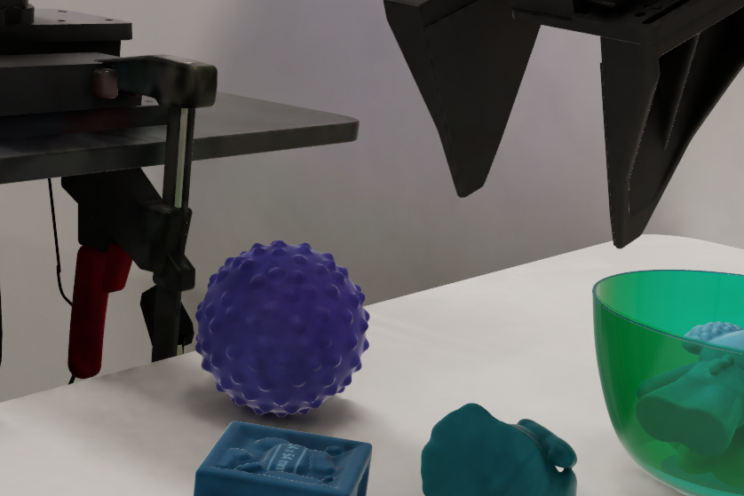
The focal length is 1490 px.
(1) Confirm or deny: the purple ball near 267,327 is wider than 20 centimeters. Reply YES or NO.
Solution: NO
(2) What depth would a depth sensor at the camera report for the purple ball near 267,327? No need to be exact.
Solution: Around 68 centimeters
